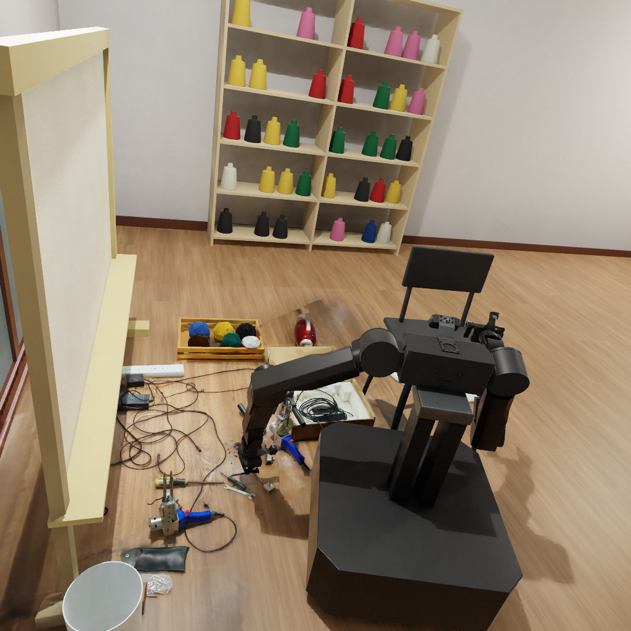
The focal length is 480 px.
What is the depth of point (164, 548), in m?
1.54
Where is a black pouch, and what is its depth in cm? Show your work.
Location: (155, 555)
Opposite edges: (124, 556), (185, 559)
Apparent size = √((185 − 124)² + (559 − 556)²) = 61 px
Actual size ≈ 18.9 cm
Depth = focal length × actual size ÷ apparent size = 480 × 18.9 ÷ 61 = 148.7 cm
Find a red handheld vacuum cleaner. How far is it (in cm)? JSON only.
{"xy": [309, 334], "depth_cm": 261.0}
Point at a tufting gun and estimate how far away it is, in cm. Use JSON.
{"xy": [280, 434], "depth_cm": 196.7}
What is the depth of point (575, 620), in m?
1.56
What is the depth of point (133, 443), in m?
1.90
